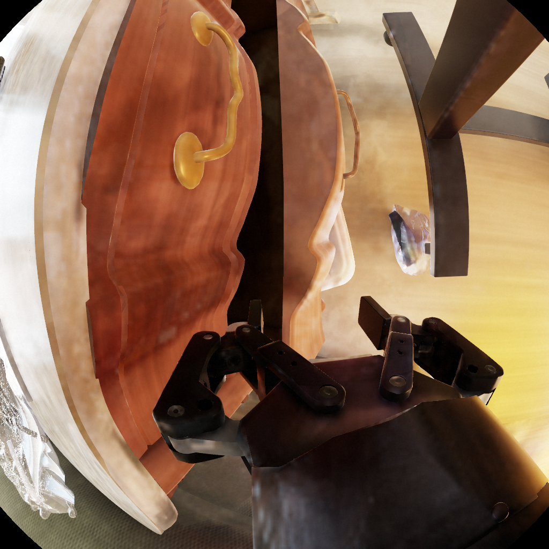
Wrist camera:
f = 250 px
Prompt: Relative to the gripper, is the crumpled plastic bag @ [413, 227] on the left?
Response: no

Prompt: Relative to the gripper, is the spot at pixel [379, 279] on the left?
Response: no

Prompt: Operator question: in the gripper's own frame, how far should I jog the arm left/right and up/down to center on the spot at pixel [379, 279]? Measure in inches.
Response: 9.0 in to the right, 3.8 in down

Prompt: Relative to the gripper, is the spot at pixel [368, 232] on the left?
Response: no

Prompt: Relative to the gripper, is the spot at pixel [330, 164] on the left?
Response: no

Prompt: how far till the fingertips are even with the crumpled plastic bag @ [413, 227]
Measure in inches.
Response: 11.1 in

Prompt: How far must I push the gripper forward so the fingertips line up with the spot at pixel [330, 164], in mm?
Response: 10 mm

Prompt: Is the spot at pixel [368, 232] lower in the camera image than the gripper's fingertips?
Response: no

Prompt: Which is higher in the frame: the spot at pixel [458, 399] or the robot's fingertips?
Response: the robot's fingertips

